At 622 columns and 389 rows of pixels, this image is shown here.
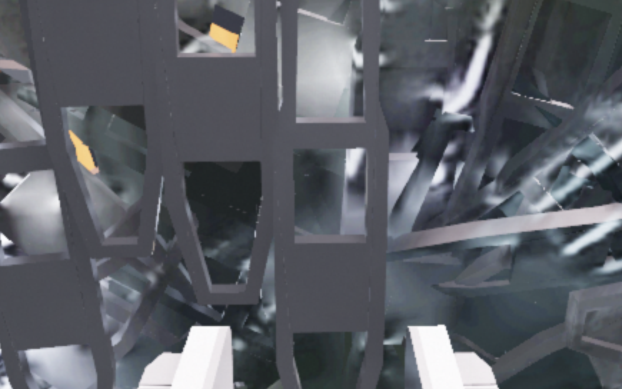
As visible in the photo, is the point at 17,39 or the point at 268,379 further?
the point at 268,379

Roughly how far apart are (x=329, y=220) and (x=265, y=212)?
0.021 meters

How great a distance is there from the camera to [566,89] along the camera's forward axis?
171mm

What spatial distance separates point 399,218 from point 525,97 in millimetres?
35

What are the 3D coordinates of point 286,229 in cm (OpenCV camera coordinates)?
(-0.5, 0.7, 17.1)

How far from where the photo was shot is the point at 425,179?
178 mm

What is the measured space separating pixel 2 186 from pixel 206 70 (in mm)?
60

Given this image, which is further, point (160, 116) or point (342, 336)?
point (342, 336)

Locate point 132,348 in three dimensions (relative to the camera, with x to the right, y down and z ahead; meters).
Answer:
(-0.040, 0.035, 0.201)

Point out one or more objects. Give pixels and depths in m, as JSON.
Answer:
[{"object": "dark grey lattice strip", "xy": [109, 45], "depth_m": 0.158}]

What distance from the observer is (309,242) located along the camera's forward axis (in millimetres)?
173

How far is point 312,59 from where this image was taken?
0.172m

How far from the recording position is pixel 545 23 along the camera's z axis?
169 mm

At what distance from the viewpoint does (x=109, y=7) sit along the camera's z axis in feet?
0.511

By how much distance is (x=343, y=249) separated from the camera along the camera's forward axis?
0.568 feet

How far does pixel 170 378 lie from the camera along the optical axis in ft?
0.500
